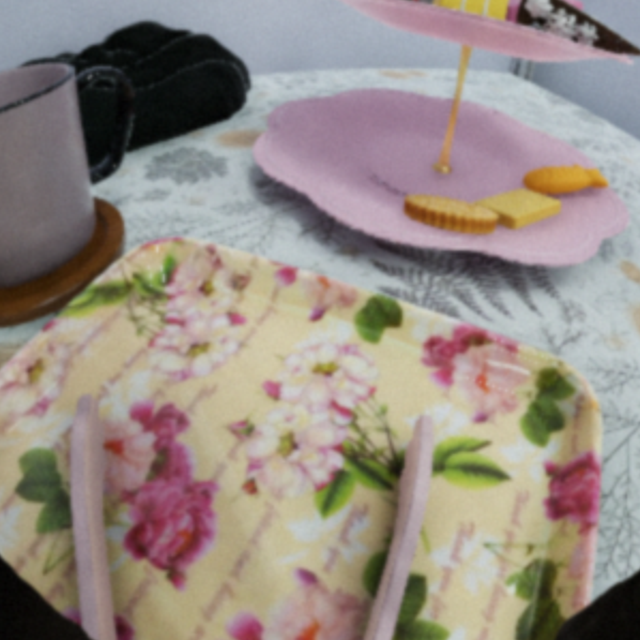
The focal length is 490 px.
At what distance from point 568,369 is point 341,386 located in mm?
92

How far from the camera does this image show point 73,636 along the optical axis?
0.06 metres

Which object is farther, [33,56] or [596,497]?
[33,56]

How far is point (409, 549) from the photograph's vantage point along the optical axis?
0.11 meters

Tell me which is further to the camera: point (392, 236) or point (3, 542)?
point (392, 236)

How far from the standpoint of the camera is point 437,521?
0.475 ft

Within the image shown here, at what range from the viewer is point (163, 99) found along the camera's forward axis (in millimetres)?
342

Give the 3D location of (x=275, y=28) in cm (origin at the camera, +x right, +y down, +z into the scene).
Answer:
(-5.0, -34.3, 50.7)

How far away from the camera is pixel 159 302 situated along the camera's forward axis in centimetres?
21.0

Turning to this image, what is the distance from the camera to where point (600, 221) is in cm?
26.6

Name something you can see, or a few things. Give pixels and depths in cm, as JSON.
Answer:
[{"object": "orange toy pastry", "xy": [561, 180], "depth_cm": 29.5}, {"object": "mauve mug", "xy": [22, 180], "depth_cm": 17.6}, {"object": "yellow rectangular biscuit", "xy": [510, 217], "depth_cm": 25.8}, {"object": "round biscuit", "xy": [431, 206], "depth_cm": 24.2}]

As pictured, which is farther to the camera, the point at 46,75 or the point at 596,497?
the point at 46,75

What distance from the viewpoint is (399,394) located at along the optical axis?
0.18 meters

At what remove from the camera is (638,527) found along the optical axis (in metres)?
0.14

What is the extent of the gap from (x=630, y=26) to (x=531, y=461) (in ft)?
2.28

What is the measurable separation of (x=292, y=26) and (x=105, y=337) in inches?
19.07

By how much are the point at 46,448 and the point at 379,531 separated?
11.8 cm

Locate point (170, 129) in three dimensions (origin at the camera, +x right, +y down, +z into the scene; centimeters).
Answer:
(-11.3, -14.7, 34.5)
